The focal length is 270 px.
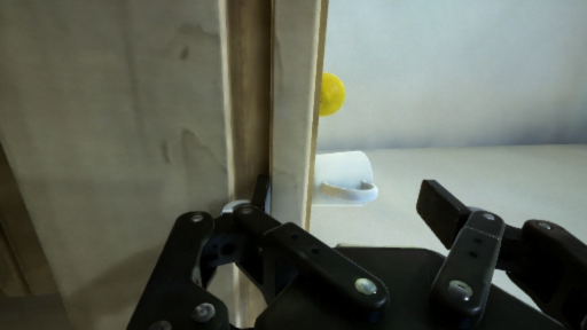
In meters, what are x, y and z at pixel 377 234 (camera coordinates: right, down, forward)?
(0.198, 0.163, 0.639)

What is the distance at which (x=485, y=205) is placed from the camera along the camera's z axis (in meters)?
0.795

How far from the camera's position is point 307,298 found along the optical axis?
74mm

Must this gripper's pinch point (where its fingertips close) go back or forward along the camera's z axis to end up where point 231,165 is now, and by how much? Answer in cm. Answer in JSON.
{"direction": "back", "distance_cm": 2.7}

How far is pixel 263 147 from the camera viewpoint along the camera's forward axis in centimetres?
15.0

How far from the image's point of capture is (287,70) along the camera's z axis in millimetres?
127

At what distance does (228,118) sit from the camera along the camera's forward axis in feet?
0.443

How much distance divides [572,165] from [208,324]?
5.369ft

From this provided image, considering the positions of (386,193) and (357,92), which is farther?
(357,92)

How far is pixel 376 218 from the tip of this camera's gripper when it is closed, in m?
0.576

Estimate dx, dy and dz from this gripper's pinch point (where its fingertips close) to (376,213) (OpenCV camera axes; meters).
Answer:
(0.191, 0.119, 0.551)

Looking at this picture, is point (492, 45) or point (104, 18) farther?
point (492, 45)

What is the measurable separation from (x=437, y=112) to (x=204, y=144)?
1311 mm

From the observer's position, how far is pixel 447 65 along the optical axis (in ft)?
3.756

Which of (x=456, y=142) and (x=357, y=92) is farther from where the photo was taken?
(x=456, y=142)

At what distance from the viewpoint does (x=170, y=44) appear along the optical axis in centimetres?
11.3

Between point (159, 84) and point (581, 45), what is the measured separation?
1.861m

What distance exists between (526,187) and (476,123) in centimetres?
46.1

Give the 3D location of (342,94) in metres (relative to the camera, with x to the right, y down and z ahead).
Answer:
(0.073, -0.106, 0.409)

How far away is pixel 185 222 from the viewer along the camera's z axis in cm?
10.1

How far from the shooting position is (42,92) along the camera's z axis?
0.363 feet

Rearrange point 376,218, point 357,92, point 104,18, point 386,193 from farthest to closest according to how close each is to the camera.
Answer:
point 357,92, point 386,193, point 376,218, point 104,18

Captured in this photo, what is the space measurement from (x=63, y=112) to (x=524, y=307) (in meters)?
0.177

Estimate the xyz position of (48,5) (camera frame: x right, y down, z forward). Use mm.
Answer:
(-91, -59, 101)

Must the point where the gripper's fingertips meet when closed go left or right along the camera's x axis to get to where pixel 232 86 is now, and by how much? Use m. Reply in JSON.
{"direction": "left", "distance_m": 0.060}

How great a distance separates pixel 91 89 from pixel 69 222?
68 mm

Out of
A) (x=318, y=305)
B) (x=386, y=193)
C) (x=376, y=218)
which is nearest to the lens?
(x=318, y=305)
